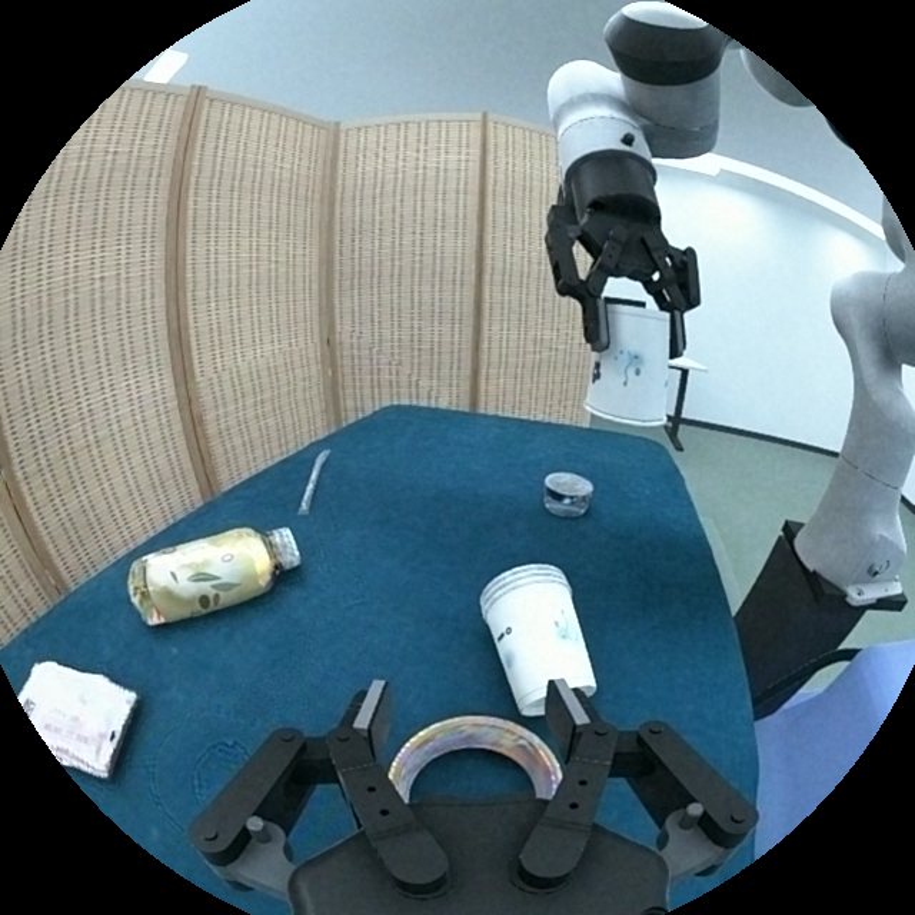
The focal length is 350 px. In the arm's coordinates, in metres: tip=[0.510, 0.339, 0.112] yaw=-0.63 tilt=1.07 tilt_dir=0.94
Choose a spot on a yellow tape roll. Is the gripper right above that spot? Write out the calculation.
Yellow tape roll: pixel (523, 747)
Where the gripper would land: (465, 757)
Gap right in the picture ≈ 0.033 m
Gap up in the picture ≈ -0.004 m
Picture right, in the arm's axes = (cos(yaw), sin(yaw)) = (cos(-0.63), sin(-0.63)) = (0.808, -0.589)
Picture up, in the arm's axes = (-sin(yaw), cos(yaw)) = (0.589, 0.808)
Move = gap right × picture right + gap up × picture up = 0.033 × (0.808, -0.589) + (-0.004) × (0.589, 0.808) = (0.024, -0.023) m
Goal = tip + move = (0.510, 0.339) + (0.024, -0.023) = (0.534, 0.316) m
Distance to move = √(0.024² + (-0.023)²) = 0.033 m
Lined up (within 0.02 m)? 0.033 ≥ 0.02, so no
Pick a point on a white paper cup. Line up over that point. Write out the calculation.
White paper cup: pixel (528, 628)
Where the gripper would land: (465, 757)
Gap right in the picture ≈ 0.041 m
Gap up in the picture ≈ 0.071 m
Picture right, in the arm's axes = (cos(yaw), sin(yaw)) = (cos(-0.63), sin(-0.63)) = (0.808, -0.589)
Picture up, in the arm's axes = (-sin(yaw), cos(yaw)) = (0.589, 0.808)
Move = gap right × picture right + gap up × picture up = 0.041 × (0.808, -0.589) + 0.071 × (0.589, 0.808) = (0.075, 0.033) m
Goal = tip + move = (0.510, 0.339) + (0.075, 0.033) = (0.585, 0.372) m
Distance to move = √(0.075² + 0.033²) = 0.082 m
Lined up to begin with (within 0.02 m)? 0.082 ≥ 0.02, so no
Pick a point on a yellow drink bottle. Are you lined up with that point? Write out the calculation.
Yellow drink bottle: pixel (182, 576)
Where the gripper would land: (465, 757)
Gap right in the picture ≈ -0.257 m
Gap up in the picture ≈ 0.095 m
Picture right, in the arm's axes = (cos(yaw), sin(yaw)) = (cos(-0.63), sin(-0.63)) = (0.808, -0.589)
Picture up, in the arm's axes = (-sin(yaw), cos(yaw)) = (0.589, 0.808)
Move = gap right × picture right + gap up × picture up = -0.257 × (0.808, -0.589) + 0.095 × (0.589, 0.808) = (-0.152, 0.228) m
Goal = tip + move = (0.510, 0.339) + (-0.152, 0.228) = (0.358, 0.567) m
Distance to move = √((-0.152)² + 0.228²) = 0.274 m
Lined up (within 0.02 m)? 0.274 ≥ 0.02, so no
